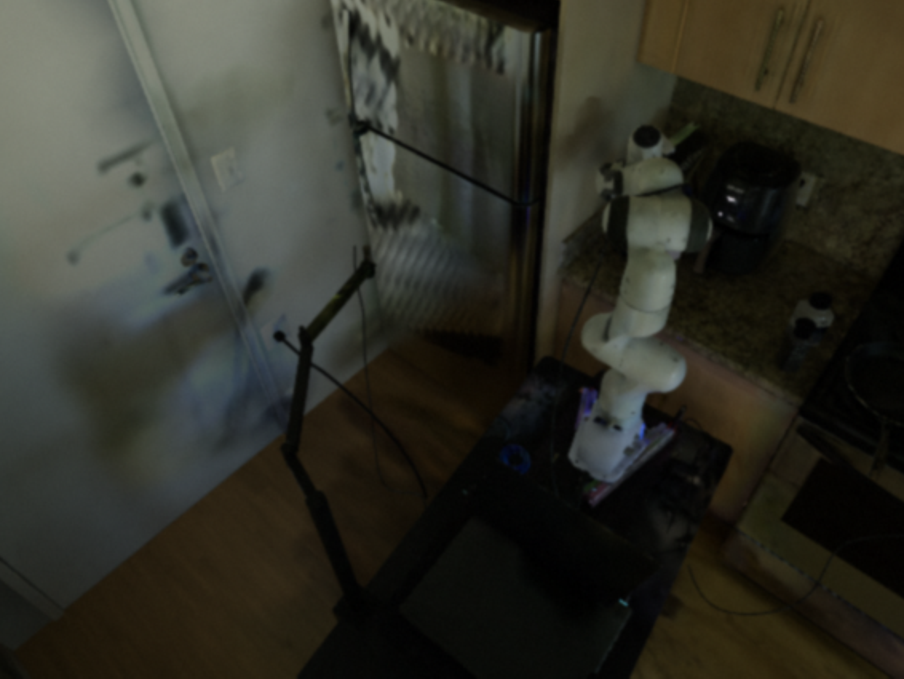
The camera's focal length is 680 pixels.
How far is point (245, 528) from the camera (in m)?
2.536
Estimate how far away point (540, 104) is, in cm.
168.3
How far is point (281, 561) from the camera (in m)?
2.447
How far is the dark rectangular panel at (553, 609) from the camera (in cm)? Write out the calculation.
Actual span ≈ 40.3 cm
Edge pixels: (450, 543), (611, 647)
Span in the image = √((611 - 450)² + (647 - 543)²) = 192 px
Distance from the camera = focal length × actual span / span in the image = 680 × 40.3 / 192 = 142.7 cm
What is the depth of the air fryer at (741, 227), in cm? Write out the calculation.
Actual span ≈ 41.0 cm
Edge pixels: (732, 276), (758, 143)
Span in the image = √((758 - 732)² + (276 - 143)²) = 136 px
Distance from the camera = focal length × actual span / span in the image = 680 × 41.0 / 136 = 205.0 cm
